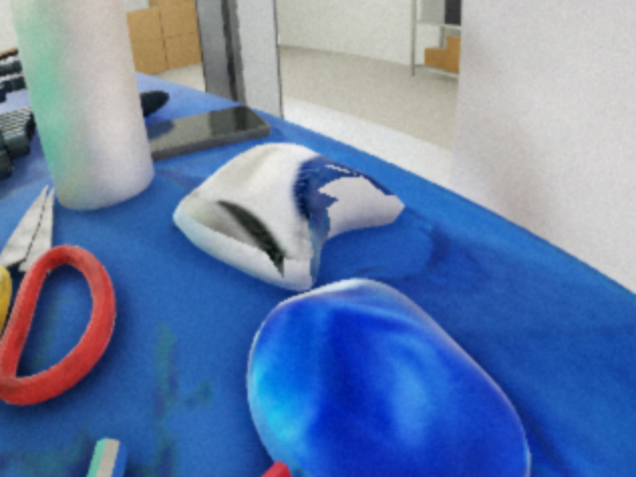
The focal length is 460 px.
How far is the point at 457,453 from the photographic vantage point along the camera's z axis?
101mm

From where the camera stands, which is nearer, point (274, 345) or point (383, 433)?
point (383, 433)

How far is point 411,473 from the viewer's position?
0.10 metres

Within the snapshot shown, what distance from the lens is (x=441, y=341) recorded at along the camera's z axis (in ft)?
0.43

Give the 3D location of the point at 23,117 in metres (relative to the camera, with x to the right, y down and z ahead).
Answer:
(-0.324, -0.146, 0.432)

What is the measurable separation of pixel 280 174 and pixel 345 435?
14.0 cm

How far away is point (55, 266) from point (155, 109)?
0.787ft

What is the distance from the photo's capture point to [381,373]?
0.12m

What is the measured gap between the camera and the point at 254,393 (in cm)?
12.7

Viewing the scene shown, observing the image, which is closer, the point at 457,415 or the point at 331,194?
the point at 457,415

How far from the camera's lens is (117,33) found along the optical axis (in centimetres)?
22.5

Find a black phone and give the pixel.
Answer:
[184, 133]

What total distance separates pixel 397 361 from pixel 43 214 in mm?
230

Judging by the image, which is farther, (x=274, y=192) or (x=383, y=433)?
(x=274, y=192)

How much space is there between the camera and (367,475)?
9.5 centimetres

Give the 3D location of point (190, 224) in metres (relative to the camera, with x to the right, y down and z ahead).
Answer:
(-0.058, -0.007, 0.206)

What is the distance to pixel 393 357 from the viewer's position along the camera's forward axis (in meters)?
0.12

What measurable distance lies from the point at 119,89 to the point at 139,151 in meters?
0.04

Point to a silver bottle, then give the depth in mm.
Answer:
(59, 27), 198 mm
